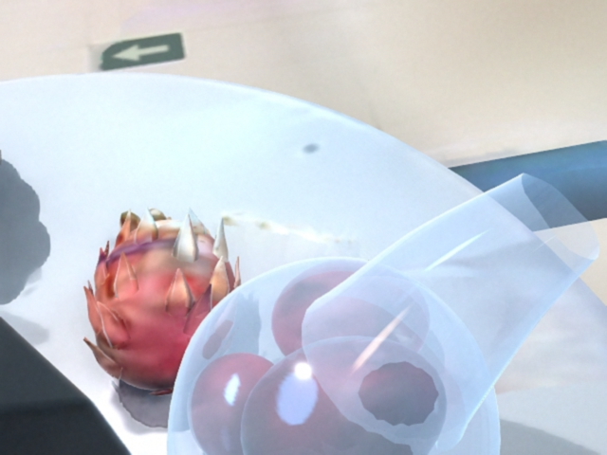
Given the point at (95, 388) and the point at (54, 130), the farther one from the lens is the point at (54, 130).
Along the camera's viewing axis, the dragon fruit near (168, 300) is 43.5 centimetres out.
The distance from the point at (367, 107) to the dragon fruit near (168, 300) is 152.9 centimetres.
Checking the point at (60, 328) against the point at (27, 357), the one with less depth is the point at (27, 357).
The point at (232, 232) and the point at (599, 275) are 117.8 centimetres apart.
